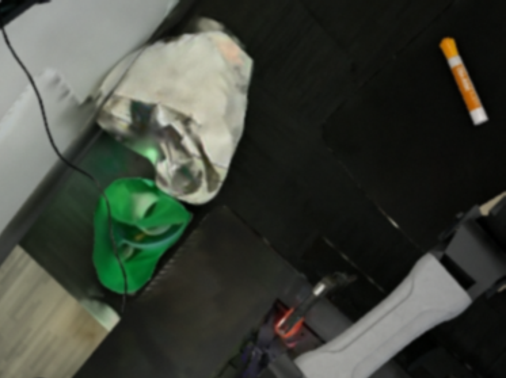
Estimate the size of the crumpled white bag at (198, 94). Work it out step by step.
Actual span ≈ 31.9 cm
Opposite edges: (151, 161), (234, 43)
Span in pixels = √((234 − 151)² + (161 − 43)²) = 144 px
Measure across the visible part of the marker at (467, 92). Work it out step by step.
Actual span ≈ 9.6 cm
Opposite edges: (452, 56), (481, 123)
Span in pixels = √((481 − 452)² + (123 − 56)²) = 73 px
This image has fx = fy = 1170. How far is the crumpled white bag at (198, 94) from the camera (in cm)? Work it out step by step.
Depth = focal length × actual span ÷ span in pixels = 1170 × 31.9 ÷ 144 = 259.2 cm
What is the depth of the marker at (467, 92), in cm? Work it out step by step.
Depth = focal length × actual span ÷ span in pixels = 1170 × 9.6 ÷ 73 = 153.9 cm
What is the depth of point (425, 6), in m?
2.536
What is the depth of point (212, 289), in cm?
167.4
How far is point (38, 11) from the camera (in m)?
2.154
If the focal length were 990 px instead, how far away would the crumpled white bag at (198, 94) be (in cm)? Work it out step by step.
Depth = focal length × actual span ÷ span in pixels = 990 × 31.9 ÷ 144 = 219.3 cm
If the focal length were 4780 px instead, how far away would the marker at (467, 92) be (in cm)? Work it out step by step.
Depth = focal length × actual span ÷ span in pixels = 4780 × 9.6 ÷ 73 = 628.6 cm
